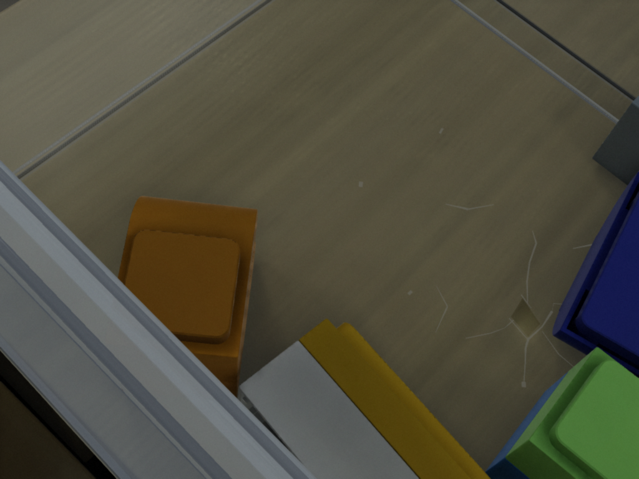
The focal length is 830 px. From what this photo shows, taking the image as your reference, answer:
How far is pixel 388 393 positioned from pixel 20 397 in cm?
102.7

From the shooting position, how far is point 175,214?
21.4cm

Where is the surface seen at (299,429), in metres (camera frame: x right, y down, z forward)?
(-0.005, 0.045, 0.197)

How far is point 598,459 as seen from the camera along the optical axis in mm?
190

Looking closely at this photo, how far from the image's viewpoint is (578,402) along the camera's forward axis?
19.6 centimetres

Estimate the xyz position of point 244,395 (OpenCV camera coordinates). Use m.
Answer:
(-0.018, 0.038, 0.201)

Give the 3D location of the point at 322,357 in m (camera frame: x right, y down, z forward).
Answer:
(0.001, 0.029, 0.206)

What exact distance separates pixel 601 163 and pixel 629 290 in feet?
0.20

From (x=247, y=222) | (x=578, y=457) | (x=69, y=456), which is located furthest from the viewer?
(x=69, y=456)

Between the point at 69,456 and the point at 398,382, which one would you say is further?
the point at 69,456

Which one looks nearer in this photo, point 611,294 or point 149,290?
point 149,290

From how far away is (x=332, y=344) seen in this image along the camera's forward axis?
8.19 inches

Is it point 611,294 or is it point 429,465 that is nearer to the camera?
point 429,465

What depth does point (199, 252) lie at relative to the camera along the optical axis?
0.20 m

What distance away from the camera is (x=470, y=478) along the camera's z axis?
19.6 cm

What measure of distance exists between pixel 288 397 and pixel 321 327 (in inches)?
0.79

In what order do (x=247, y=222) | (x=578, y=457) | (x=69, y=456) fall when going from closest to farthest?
(x=578, y=457), (x=247, y=222), (x=69, y=456)

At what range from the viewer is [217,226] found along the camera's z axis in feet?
0.70

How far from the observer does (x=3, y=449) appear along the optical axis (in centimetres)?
37.9

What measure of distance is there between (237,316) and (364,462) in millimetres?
46

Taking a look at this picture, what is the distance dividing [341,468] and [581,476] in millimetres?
56

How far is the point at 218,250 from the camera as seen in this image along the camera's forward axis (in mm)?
204
